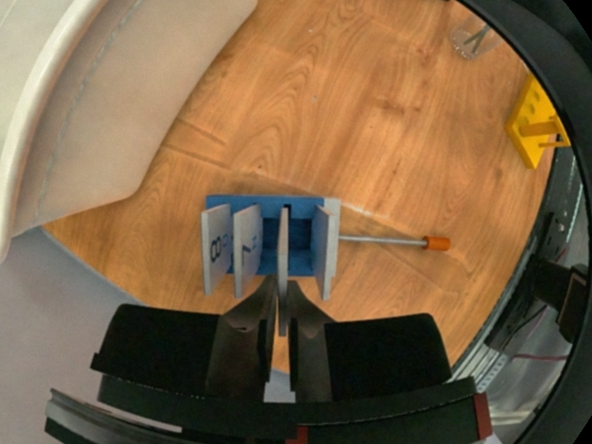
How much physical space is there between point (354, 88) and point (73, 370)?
399 mm

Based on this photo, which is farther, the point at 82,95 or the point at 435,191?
the point at 435,191

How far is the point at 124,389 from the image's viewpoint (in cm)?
2.4

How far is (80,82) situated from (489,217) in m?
0.400

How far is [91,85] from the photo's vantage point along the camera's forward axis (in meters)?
0.090

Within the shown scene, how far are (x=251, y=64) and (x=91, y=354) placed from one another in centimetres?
34.8

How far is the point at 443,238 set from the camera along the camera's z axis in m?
0.243

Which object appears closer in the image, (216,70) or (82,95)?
(82,95)

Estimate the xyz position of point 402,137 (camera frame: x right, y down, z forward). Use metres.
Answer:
(0.111, -0.087, 0.238)

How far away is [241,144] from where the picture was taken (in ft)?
0.764

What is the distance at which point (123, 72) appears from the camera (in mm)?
109

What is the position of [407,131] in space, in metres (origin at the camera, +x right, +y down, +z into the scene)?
(0.118, -0.095, 0.237)

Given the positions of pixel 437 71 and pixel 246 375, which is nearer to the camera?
pixel 246 375

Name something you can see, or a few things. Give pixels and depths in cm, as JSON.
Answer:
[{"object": "thin rectangular plate", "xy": [281, 237], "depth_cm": 14.2}, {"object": "orange-handled rod", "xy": [427, 241], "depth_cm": 24.0}]

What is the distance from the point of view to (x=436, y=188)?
0.247m

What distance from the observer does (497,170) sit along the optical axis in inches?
9.71

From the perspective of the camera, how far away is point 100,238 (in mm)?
240

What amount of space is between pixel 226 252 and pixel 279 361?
164mm
